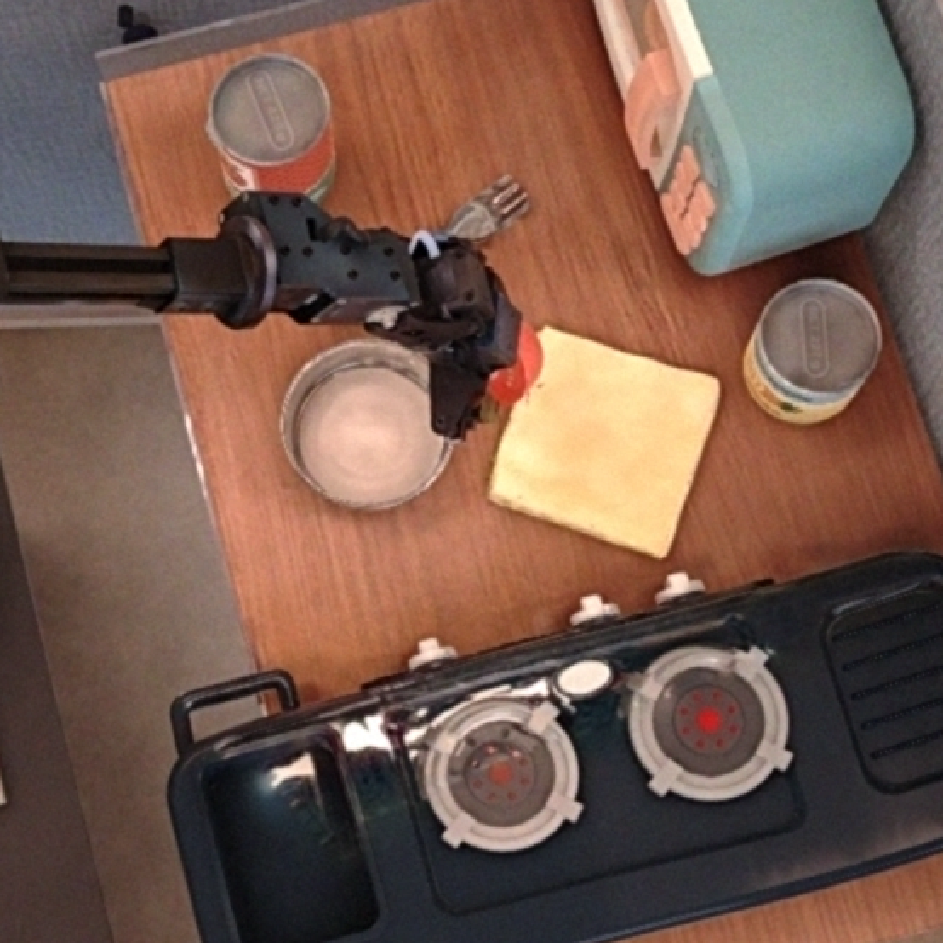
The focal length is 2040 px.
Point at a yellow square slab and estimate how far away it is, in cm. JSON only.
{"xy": [569, 443], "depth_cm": 114.4}
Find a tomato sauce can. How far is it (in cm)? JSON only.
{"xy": [274, 145], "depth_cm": 111.8}
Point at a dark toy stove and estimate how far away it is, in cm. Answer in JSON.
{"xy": [324, 800], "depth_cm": 109.9}
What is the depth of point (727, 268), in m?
1.131
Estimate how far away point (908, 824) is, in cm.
105.3
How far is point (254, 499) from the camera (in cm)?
115.2
